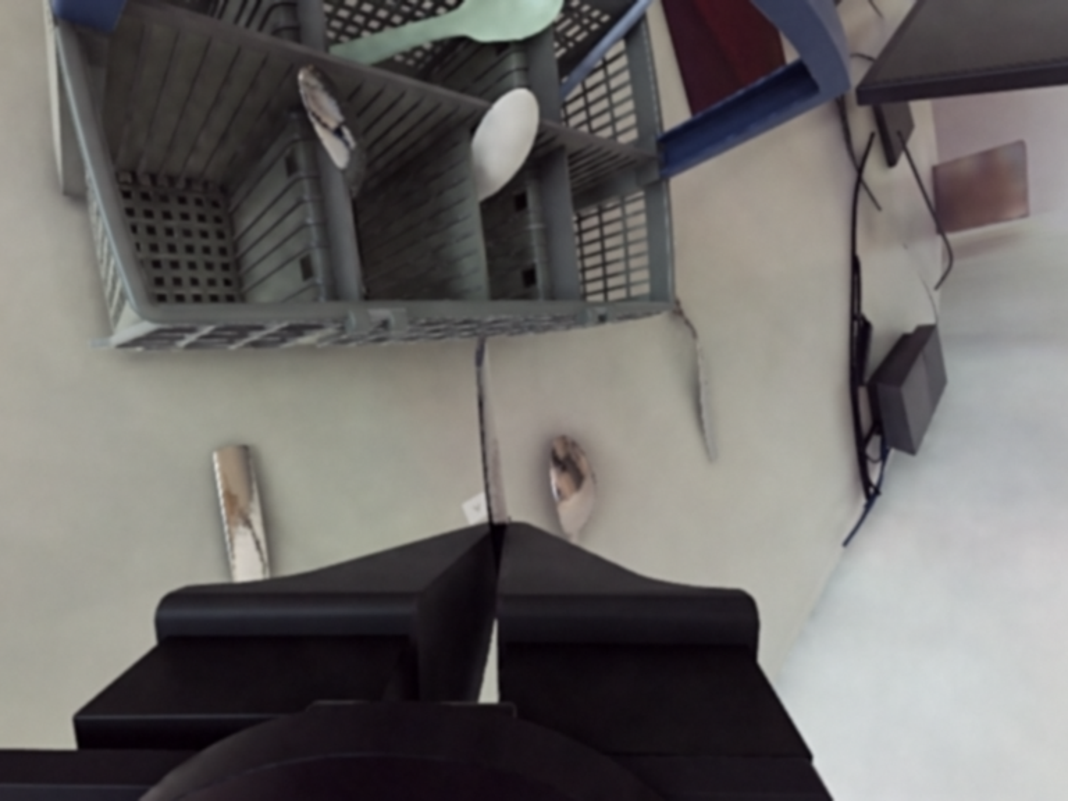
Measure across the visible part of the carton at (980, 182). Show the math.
Physical size ≈ 14.9 cm
Opposite edges: (974, 153), (990, 225)
Size in the image = √((990 - 974)² + (225 - 153)²) = 74 px
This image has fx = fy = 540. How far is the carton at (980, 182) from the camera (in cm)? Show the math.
Distance from the camera = focal length × physical size / size in the image = 540 × 14.9 / 74 = 108.7 cm
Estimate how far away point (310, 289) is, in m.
0.181
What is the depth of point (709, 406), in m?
0.495
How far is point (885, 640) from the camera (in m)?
0.587
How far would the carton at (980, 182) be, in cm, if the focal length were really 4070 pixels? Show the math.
Distance from the camera = focal length × physical size / size in the image = 4070 × 14.9 / 74 = 819.5 cm
